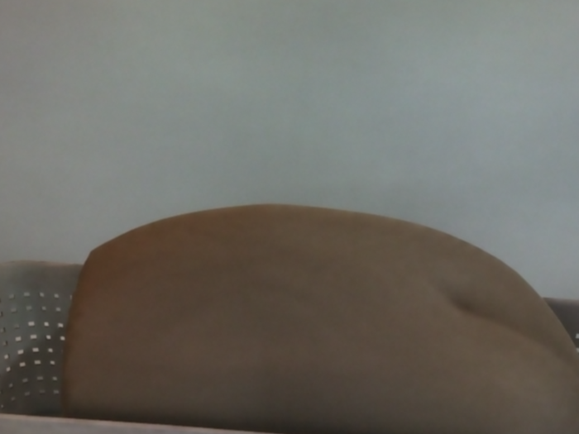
How far does the point at x=523, y=69 lie from the point of view of this shot? (in centimeters) Answer: Around 47.5 centimetres.
distance from camera to the point at x=145, y=174? (in centimeters) Answer: About 51.5 centimetres.
Which is closer: the point at x=381, y=381, the point at x=305, y=191? Answer: That would be the point at x=381, y=381.
Of the point at x=96, y=308 and the point at x=275, y=49, which one is farther from the camera? Answer: I'd go with the point at x=275, y=49.
I'm wondering how far the point at x=43, y=97 is from the point at x=523, y=69. (in centimeters) Answer: Around 18.1 centimetres, point to point.
Please report the distance between the lens and the point at x=43, y=97. (in centimeters) Answer: Approximately 51.0 centimetres.
